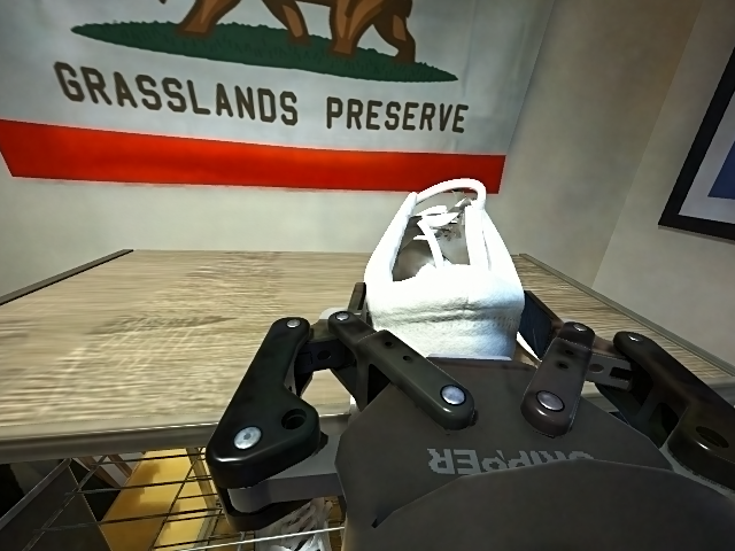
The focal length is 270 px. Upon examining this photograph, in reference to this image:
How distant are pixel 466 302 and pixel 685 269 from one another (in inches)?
48.16

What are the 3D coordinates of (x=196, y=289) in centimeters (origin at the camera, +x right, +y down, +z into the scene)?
(-17.8, 1.5, 31.1)

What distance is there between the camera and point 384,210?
91.7cm

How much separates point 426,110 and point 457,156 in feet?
0.557

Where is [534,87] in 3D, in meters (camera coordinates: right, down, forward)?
(0.534, -0.593, 0.793)

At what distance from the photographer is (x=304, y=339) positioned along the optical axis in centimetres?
10.5

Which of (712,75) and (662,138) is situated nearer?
(712,75)

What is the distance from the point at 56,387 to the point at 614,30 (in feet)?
4.504

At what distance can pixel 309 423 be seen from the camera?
0.069 metres

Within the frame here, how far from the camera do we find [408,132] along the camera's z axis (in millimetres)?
814

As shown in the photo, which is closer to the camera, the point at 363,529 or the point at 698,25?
the point at 363,529

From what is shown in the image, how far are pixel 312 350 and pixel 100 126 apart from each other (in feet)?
3.342

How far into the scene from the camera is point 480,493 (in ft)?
0.114

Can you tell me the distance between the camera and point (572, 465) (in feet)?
0.113

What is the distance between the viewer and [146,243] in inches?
35.81

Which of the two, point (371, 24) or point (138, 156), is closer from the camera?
point (371, 24)

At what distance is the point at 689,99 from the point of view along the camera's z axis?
2.490 ft
